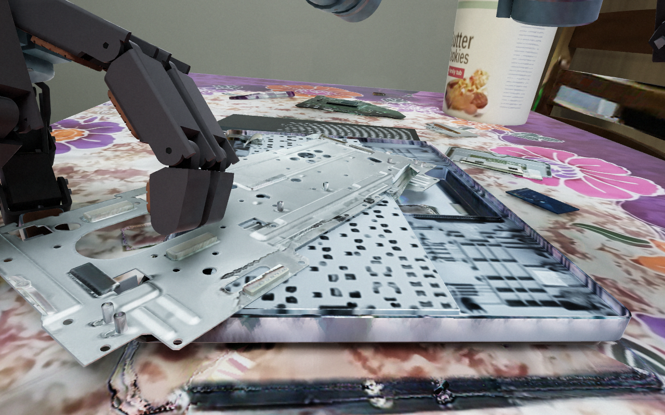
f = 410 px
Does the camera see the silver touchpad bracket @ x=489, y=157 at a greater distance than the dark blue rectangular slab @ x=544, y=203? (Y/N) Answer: Y
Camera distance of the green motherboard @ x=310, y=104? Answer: approximately 28.3 in
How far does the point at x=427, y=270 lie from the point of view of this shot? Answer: approximately 8.1 in
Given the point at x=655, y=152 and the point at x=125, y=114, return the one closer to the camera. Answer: the point at x=125, y=114
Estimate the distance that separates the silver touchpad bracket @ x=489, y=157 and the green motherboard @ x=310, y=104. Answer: approximately 13.3 in
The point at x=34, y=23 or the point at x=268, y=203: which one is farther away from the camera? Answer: the point at x=268, y=203
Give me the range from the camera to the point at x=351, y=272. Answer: approximately 7.8 in
